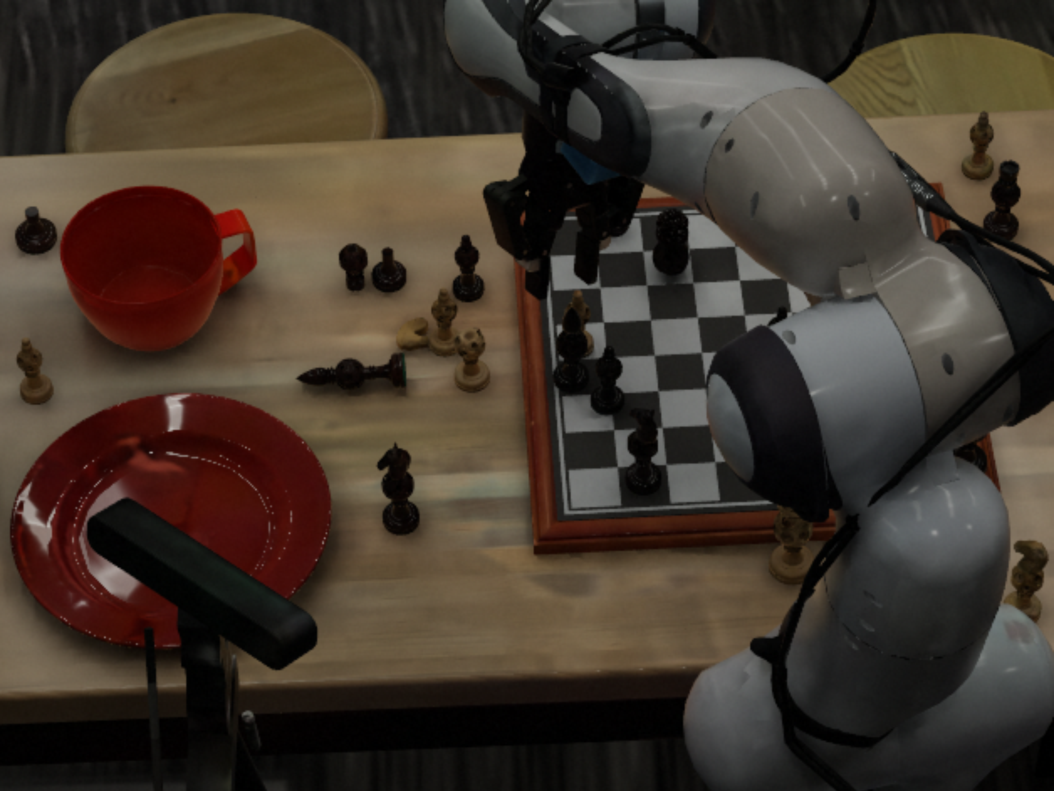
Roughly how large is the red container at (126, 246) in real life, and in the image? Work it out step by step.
Actual span ≈ 14.2 cm
Edge pixels: (92, 322), (200, 201)
Apparent span = √((200 - 92)² + (322 - 201)²) = 162 px
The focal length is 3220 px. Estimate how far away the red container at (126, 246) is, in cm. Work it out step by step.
Distance = focal length · actual span / apparent span = 3220 · 14.2 / 162 = 282.2 cm
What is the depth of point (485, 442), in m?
2.654
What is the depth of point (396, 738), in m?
2.590
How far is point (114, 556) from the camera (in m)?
2.067
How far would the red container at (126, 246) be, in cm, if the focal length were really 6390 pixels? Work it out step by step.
Distance = focal length · actual span / apparent span = 6390 · 14.2 / 162 = 560.1 cm
